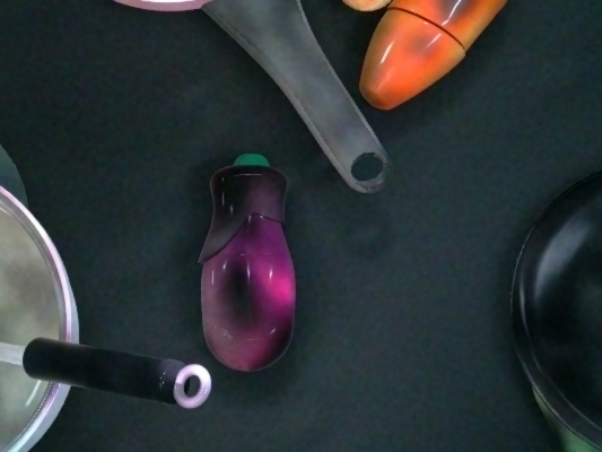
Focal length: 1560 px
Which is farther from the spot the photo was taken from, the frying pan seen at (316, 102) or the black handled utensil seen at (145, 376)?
I'd go with the frying pan.

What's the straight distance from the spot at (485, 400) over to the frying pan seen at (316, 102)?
roughly 4.9 inches

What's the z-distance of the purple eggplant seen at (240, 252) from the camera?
About 21.5 inches from the camera.

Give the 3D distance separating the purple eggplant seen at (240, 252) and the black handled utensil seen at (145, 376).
It's about 3.4 inches.

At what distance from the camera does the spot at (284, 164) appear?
22.8 inches, roughly.

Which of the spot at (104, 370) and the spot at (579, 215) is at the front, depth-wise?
Going with the spot at (104, 370).

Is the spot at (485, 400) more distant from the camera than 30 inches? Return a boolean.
False

